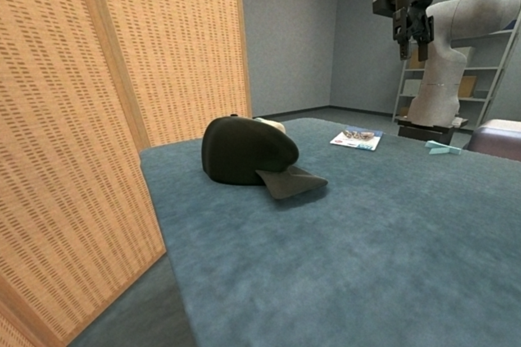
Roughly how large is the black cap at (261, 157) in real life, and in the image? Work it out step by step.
Actual size ~ 22.5 cm
Endpoints: (202, 141), (306, 170)
Apparent size = sqrt((306 - 202)**2 + (170 - 141)**2) = 108 px
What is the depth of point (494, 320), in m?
0.167
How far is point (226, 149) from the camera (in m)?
0.353
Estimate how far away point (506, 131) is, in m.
0.591
